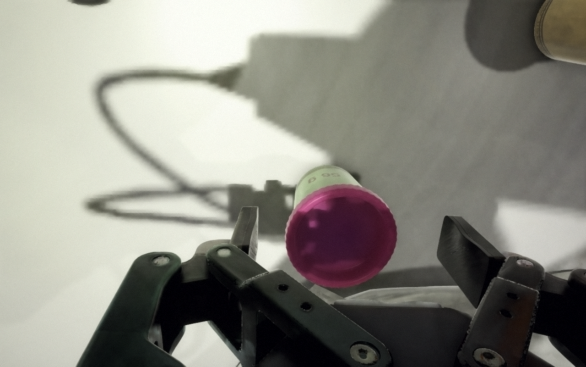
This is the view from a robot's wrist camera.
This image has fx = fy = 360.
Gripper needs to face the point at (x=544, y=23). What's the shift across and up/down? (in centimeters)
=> Right: 9.9 centimeters; up: 8.8 centimeters
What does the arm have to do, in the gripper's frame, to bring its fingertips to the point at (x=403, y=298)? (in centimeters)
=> Right: 4.0 centimeters; down: 6.1 centimeters; forward: 1.9 centimeters
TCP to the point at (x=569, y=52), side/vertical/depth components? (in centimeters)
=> Right: 10.4 centimeters; up: 7.5 centimeters; forward: 2.1 centimeters
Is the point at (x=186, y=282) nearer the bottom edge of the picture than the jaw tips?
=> Yes
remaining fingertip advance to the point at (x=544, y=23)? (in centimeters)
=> 3.6 centimeters
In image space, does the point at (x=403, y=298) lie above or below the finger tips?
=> Below
